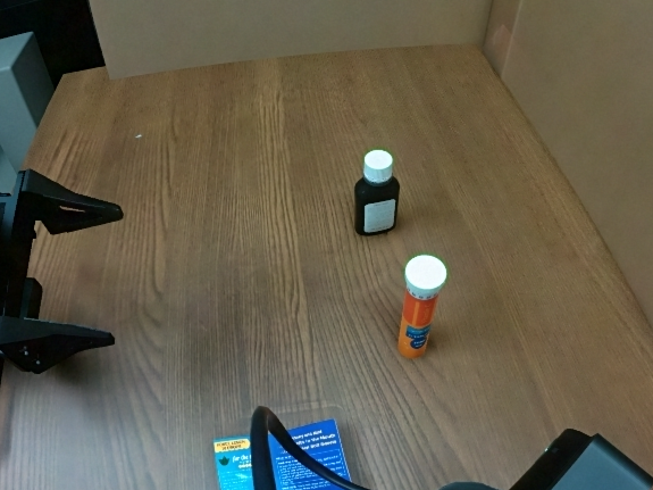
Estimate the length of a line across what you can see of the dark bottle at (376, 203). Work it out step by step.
True span ~ 4.9 cm
Edge pixels: (354, 203), (398, 203)
Span in pixels = 398 - 354 = 44 px
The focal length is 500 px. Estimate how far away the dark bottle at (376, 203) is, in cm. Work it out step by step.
Distance = focal length * true span / span in pixels = 500 * 4.9 / 44 = 55.7 cm
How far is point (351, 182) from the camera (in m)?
0.646
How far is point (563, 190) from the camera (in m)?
0.663
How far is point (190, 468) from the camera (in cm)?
37.9
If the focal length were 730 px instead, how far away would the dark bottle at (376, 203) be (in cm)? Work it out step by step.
Distance = focal length * true span / span in pixels = 730 * 4.9 / 44 = 81.3 cm
